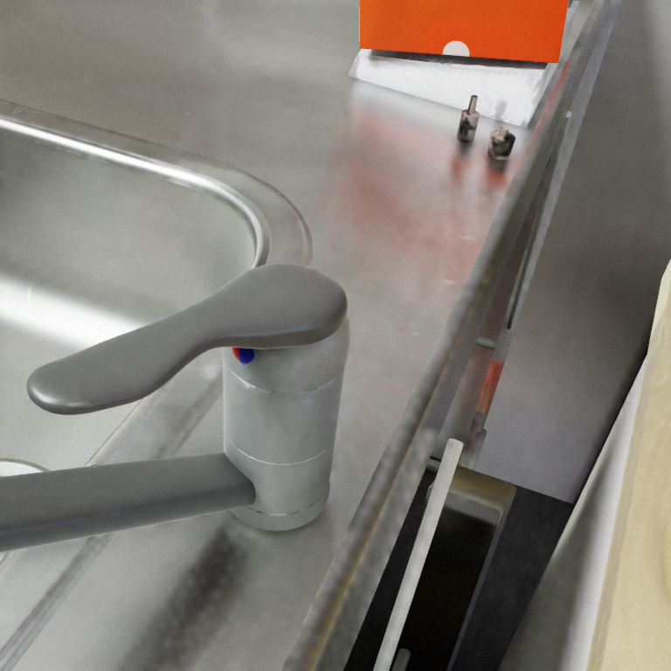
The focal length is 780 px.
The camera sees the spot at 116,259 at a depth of fifty-seven centimetres.
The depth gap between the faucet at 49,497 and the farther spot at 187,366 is fifteen centimetres.
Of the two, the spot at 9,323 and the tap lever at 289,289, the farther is the spot at 9,323.
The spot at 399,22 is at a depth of sixty-two centimetres.
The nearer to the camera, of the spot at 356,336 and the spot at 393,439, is the spot at 393,439.
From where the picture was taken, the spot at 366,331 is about forty-one centimetres away.
